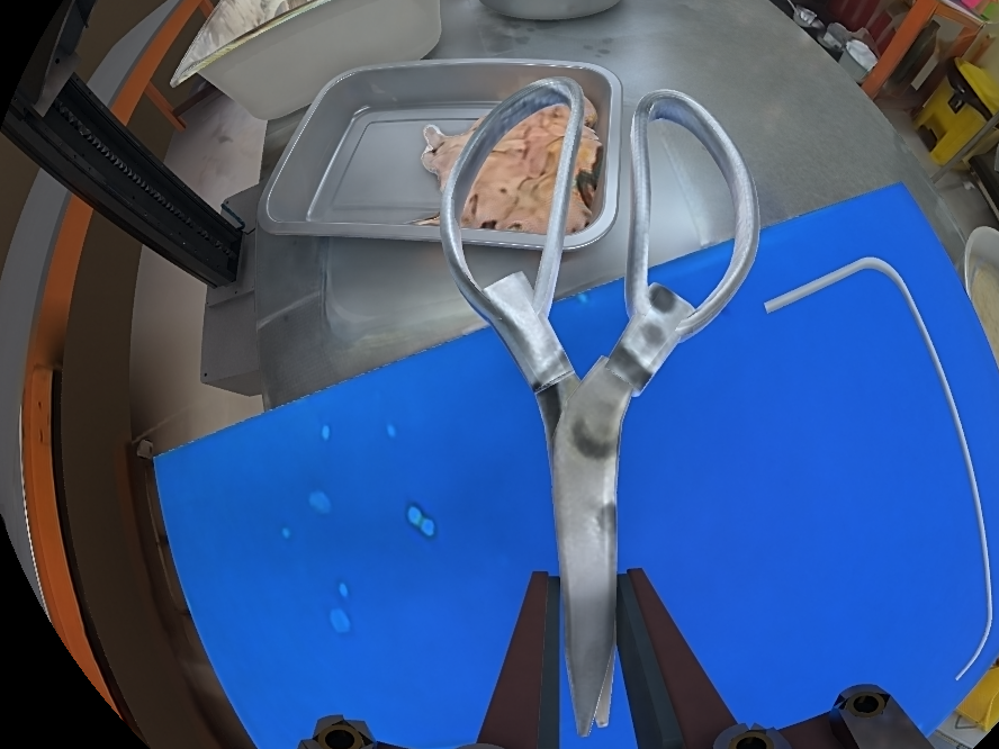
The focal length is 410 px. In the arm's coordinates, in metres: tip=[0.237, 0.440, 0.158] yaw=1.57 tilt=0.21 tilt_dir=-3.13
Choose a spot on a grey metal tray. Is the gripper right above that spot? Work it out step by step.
Grey metal tray: at (378, 149)
Going straight down, the gripper lands at: (577, 546)
Gap right in the picture ≈ -0.187 m
Gap up in the picture ≈ 0.318 m
Picture right, in the arm's axes = (cos(yaw), sin(yaw)) = (cos(1.57), sin(1.57)) = (0.001, 1.000)
Picture up, in the arm's axes = (-sin(yaw), cos(yaw)) = (-1.000, 0.001)
Move = gap right * picture right + gap up * picture up = -0.187 * (0.001, 1.000) + 0.318 * (-1.000, 0.001) = (-0.318, -0.187) m
Target = tip + move = (0.237, 0.440) + (-0.318, -0.187) = (-0.081, 0.253) m
Length of the move = sqrt((-0.318)^2 + (-0.187)^2) = 0.369 m
Lined up (within 0.02 m)? 0.369 >= 0.02, so no
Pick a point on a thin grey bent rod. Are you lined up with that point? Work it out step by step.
Thin grey bent rod: at (780, 300)
Going straight down, the gripper lands at: (577, 546)
Gap right in the picture ≈ 0.113 m
Gap up in the picture ≈ 0.117 m
Picture right, in the arm's axes = (cos(yaw), sin(yaw)) = (cos(1.57), sin(1.57)) = (0.001, 1.000)
Picture up, in the arm's axes = (-sin(yaw), cos(yaw)) = (-1.000, 0.001)
Move = gap right * picture right + gap up * picture up = 0.113 * (0.001, 1.000) + 0.117 * (-1.000, 0.001) = (-0.117, 0.113) m
Target = tip + move = (0.237, 0.440) + (-0.117, 0.113) = (0.120, 0.553) m
Length of the move = sqrt((-0.117)^2 + 0.113^2) = 0.163 m
Lined up (within 0.02 m)? 0.163 >= 0.02, so no
